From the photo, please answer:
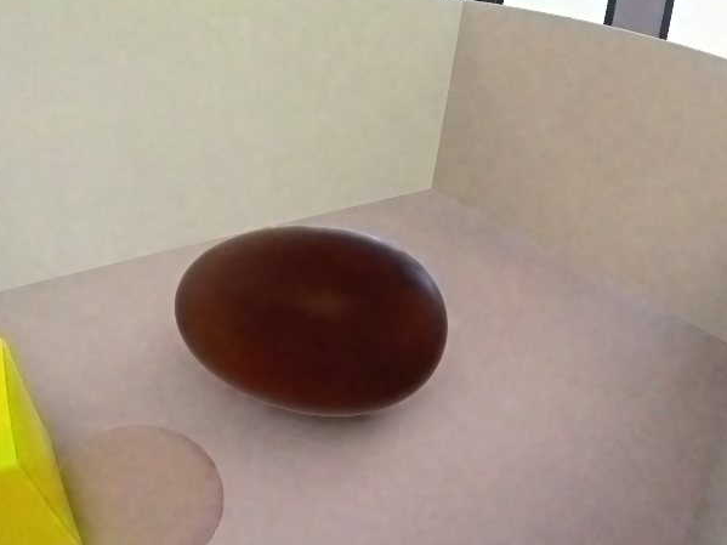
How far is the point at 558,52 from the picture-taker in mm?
150

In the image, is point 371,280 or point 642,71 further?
point 642,71

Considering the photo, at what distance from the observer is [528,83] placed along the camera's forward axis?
16.5cm

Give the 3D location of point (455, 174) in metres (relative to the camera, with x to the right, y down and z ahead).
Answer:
(0.042, -0.045, 0.208)

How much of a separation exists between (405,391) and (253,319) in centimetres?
3.1

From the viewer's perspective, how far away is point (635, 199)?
0.478 feet

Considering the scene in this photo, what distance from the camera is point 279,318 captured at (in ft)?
0.256

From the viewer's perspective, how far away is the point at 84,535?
6.5cm

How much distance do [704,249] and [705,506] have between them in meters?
0.094

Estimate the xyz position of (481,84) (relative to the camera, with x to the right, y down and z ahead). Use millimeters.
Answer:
(50, -79, 182)

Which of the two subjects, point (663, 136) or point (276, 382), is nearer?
point (276, 382)

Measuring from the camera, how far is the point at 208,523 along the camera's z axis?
73mm

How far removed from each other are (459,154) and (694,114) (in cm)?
10.7

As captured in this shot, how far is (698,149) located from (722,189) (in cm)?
1.6

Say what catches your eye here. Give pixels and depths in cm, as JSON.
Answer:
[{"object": "dark brown egg", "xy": [347, 356], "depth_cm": 7.8}]

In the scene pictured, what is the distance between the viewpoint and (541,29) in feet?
0.499

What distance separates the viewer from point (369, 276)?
0.081 metres

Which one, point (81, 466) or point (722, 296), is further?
point (722, 296)
